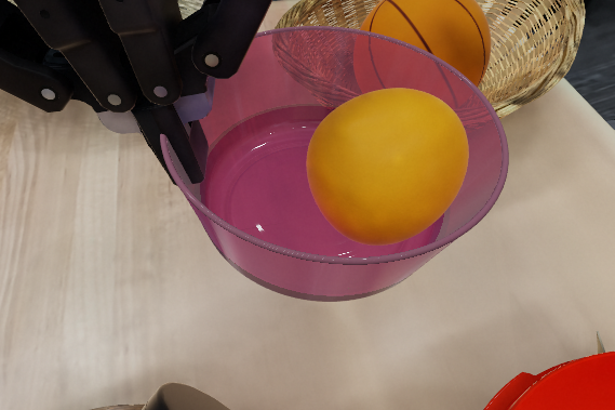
How wide is the orange fruit from the gripper's point of view?
A. 5.6 centimeters
B. 2.6 centimeters
Answer: A
How far does the camera sit from the orange fruit?
A. 21.7 centimeters
B. 10.9 centimeters
C. 15.4 centimeters
D. 30.6 centimeters
Answer: C
